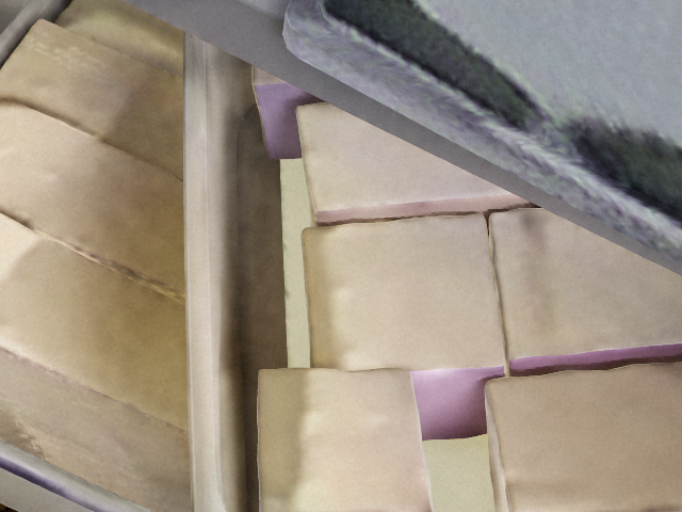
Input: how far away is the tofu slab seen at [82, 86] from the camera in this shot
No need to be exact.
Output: about 1.5 m
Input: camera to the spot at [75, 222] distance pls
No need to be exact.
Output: about 1.4 m
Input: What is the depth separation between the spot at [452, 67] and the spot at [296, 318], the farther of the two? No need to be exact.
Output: about 0.4 m
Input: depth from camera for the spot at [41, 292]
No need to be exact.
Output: about 1.4 m
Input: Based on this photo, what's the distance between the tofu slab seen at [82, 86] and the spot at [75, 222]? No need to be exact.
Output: about 0.1 m
